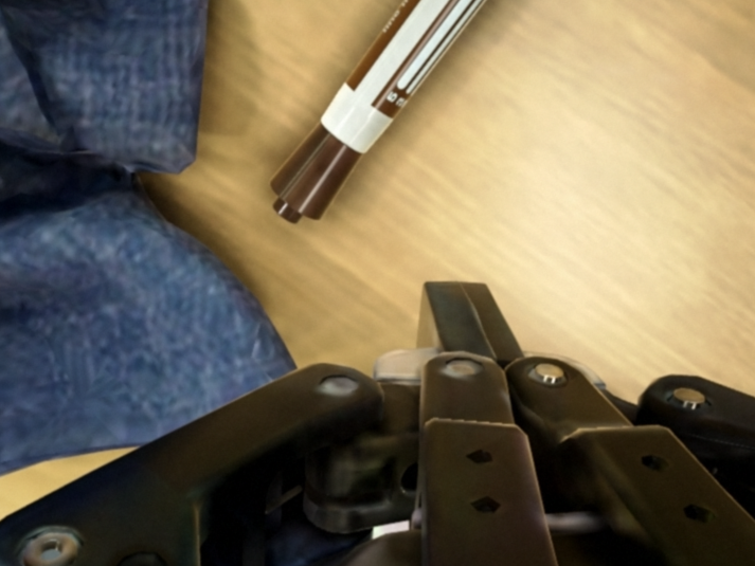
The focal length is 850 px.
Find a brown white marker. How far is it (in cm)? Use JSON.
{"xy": [448, 12], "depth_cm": 21.8}
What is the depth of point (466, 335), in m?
0.14
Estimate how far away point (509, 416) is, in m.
0.11
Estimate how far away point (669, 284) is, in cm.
26.2
